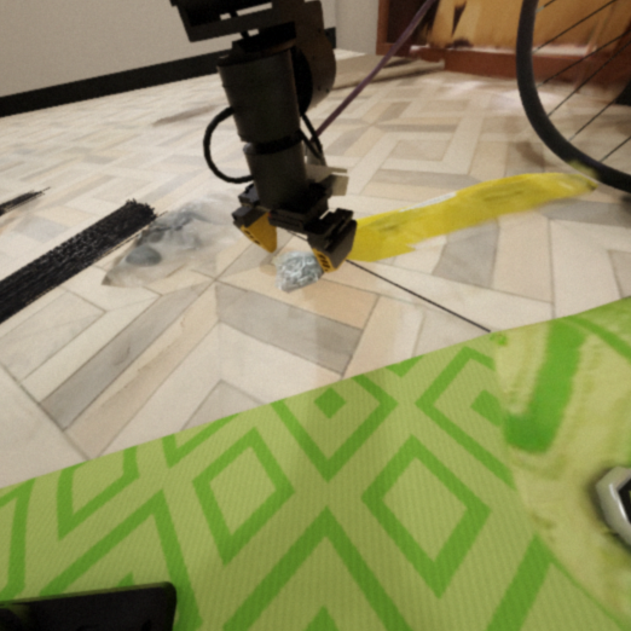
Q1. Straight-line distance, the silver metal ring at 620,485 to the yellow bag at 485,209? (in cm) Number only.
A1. 32.1

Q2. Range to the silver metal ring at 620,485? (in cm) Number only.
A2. 15.6

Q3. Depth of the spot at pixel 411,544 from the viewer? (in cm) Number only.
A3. 15.7

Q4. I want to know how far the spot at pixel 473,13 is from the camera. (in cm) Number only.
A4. 80.6

